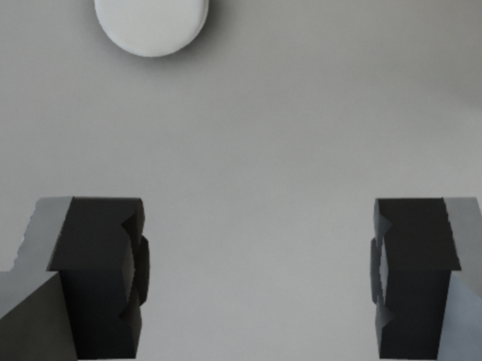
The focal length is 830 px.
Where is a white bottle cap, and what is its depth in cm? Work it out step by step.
Pixel: (149, 13)
Endpoints: (95, 0), (209, 0)
Size in the image = 209 - 95 = 114 px
Actual size ≈ 2.9 cm
Depth = focal length · actual size / size in the image = 830 · 2.9 / 114 = 21.1 cm
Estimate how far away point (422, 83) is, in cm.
22.9
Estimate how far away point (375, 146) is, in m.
0.232
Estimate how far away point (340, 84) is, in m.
0.229
